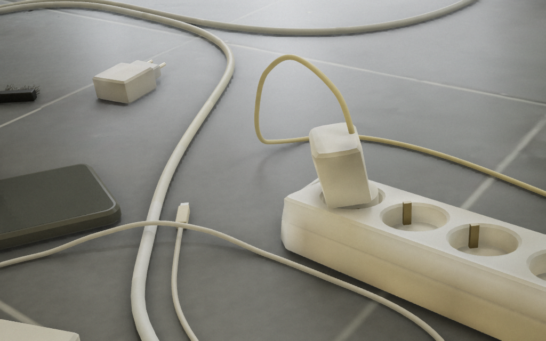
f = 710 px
how far the white charger plug located at [129, 79] from the dark wire brush located at [8, 94]
I need it in centimeters.
It comes to 13.6 centimetres.
What's the distance to the white power cord located at [120, 6] from the camera position? I need it in centimeters.
The depth is 101.9 centimetres.
Depth check: is the white adapter located at [350, 171] in front of the flat grey rounded slab located at [71, 204] from the camera's point of view? Return a boolean.
True
I need to know: is the dark wire brush located at [8, 94] over 130 centimetres from the camera? Return a boolean.
False
For the log: distance between the beige charging cable located at [326, 81] and the thin white charging cable located at [351, 286]? I need it in centimeters.
Just about 12.7 centimetres.
